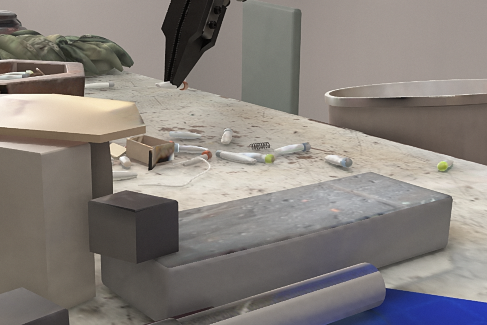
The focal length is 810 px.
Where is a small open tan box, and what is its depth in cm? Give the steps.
Pixel: (165, 152)
Edge pixels: (126, 147), (173, 159)
Apparent size = √((173 − 126)² + (159 − 147)²) = 49 px
True size ≈ 3.1 cm
Depth = focal length × true size ÷ apparent size = 810 × 3.1 ÷ 49 = 51.2 cm
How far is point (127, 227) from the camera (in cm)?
27.5
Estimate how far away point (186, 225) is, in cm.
31.8
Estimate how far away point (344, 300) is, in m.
0.280
